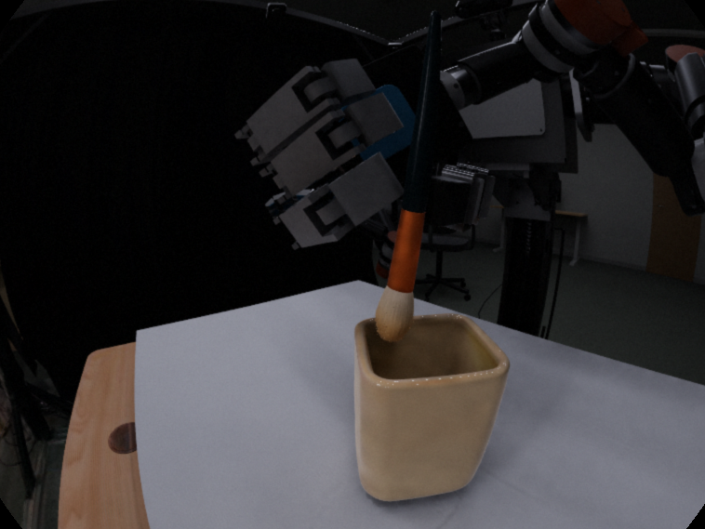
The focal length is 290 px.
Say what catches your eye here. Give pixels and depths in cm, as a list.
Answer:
- beige square cup (452,403): 12.3 cm
- makeup brush (423,142): 12.5 cm

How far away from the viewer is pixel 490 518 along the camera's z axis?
124mm

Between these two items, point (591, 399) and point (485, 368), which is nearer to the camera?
point (485, 368)

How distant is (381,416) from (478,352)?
78mm

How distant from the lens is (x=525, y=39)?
195 mm

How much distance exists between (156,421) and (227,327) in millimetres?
227

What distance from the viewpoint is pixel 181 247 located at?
42.99 inches

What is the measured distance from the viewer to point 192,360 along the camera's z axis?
32.9 centimetres

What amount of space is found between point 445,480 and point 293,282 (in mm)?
1418

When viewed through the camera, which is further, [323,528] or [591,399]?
[591,399]

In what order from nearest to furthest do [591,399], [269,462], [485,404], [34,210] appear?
[485,404] < [269,462] < [591,399] < [34,210]

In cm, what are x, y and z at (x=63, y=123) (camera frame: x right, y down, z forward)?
(-108.3, -53.1, 61.3)

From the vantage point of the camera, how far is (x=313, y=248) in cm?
152.6

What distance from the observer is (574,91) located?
0.353 m

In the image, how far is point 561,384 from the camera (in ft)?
0.817

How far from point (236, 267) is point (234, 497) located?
1281mm

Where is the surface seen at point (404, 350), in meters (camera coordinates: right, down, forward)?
(0.037, 0.063, 0.203)

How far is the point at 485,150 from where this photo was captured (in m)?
0.538
